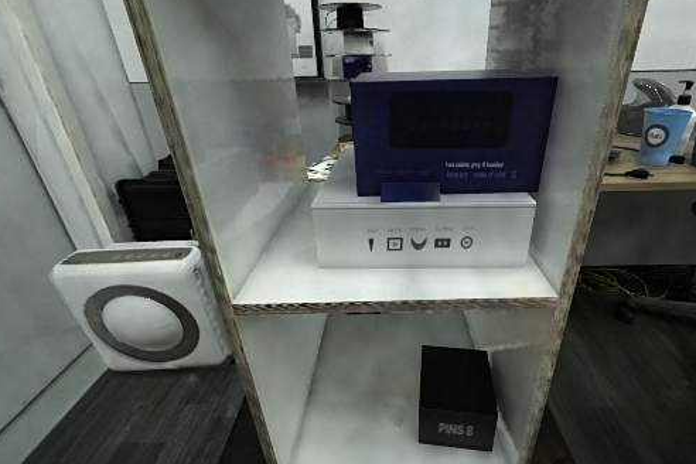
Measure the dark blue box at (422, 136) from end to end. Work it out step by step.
Physical size: about 17.6 cm
Endpoints: (353, 138), (548, 133)
Size in the image = sqrt((548 - 353)^2 + (138 - 133)^2) = 195 px
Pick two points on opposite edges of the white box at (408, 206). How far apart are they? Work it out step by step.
Physical size: about 20.5 cm
Endpoints: (311, 206), (535, 206)
Size in the image = 535 - 311 = 224 px
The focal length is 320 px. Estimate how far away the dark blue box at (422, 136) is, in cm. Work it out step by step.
Distance = focal length * physical size / size in the image = 320 * 17.6 / 195 = 28.9 cm
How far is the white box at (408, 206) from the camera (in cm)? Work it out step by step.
Distance = focal length * physical size / size in the image = 320 * 20.5 / 224 = 29.3 cm
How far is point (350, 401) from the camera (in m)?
0.505
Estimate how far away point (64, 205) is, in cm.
109.6
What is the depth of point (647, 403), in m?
0.989
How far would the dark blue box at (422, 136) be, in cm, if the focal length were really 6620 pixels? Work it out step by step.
Distance = focal length * physical size / size in the image = 6620 * 17.6 / 195 = 597.5 cm
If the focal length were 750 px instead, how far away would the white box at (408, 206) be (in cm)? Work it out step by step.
Distance = focal length * physical size / size in the image = 750 * 20.5 / 224 = 68.6 cm
